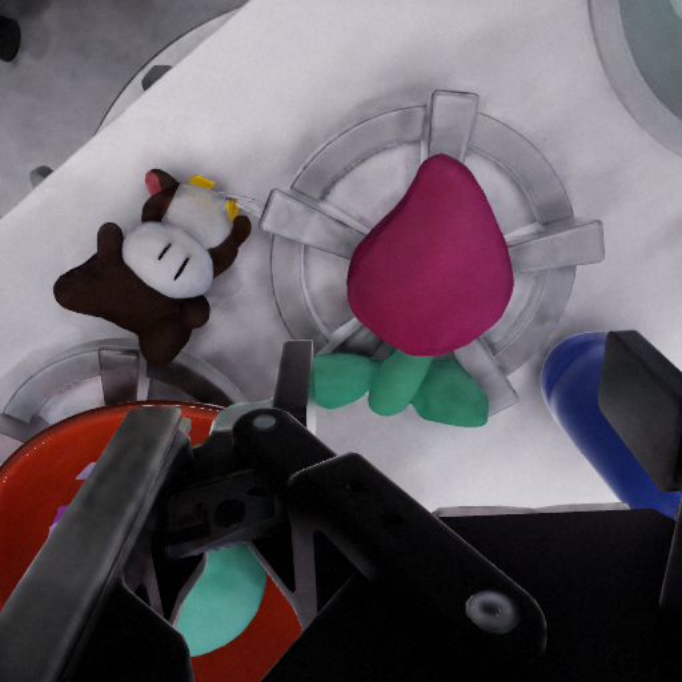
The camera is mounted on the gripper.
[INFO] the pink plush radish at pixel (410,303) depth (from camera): 23.2 cm.
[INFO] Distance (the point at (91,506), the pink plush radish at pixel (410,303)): 15.6 cm.
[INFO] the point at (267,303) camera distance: 29.7 cm.
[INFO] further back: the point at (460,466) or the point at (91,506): The point at (460,466).
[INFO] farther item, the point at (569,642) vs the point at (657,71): The point at (657,71).
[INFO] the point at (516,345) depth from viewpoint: 29.3 cm.
